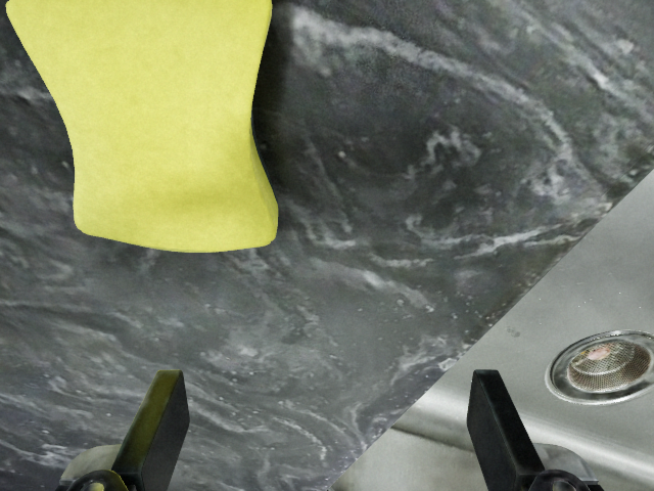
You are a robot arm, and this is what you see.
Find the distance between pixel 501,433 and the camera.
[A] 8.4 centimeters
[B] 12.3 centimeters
B
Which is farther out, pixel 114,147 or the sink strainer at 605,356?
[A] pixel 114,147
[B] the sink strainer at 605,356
B
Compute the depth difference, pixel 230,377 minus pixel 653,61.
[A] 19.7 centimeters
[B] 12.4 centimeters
B
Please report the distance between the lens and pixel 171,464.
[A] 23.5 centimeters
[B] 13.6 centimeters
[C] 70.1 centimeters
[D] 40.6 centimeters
B
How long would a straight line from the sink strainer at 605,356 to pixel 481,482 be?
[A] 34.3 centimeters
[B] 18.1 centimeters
B
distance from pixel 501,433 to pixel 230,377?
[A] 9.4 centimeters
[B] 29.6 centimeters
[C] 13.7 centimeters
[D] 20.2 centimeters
D
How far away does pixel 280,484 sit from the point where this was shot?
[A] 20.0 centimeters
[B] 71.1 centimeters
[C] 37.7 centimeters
C
